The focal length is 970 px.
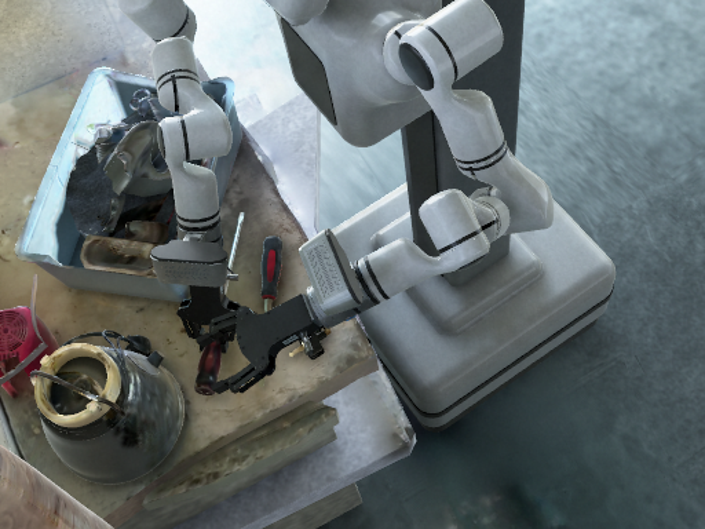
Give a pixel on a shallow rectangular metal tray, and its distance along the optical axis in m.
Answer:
[92,250], 1.435 m

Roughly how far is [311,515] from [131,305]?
868 millimetres

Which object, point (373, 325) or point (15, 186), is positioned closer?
point (15, 186)

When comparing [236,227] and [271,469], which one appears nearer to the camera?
[236,227]

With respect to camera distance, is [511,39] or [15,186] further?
[15,186]

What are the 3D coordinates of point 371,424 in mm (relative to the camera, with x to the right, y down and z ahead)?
(36, 309, 1873)

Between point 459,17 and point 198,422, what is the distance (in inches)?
26.90

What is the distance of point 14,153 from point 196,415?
606mm

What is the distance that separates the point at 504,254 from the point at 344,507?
69.3cm

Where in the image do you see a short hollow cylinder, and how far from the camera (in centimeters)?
(145, 234), 143.7 centimeters

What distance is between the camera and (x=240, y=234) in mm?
1559

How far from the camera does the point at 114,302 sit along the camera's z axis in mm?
1526

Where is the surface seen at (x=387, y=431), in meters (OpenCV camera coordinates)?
(0.067, 0.320, 1.863)

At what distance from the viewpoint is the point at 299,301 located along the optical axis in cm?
116.2

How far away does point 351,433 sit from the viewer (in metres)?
1.869

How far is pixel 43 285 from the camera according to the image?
1554mm

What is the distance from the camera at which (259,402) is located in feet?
4.660

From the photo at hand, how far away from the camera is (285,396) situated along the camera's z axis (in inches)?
55.94

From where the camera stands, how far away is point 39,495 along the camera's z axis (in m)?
0.963
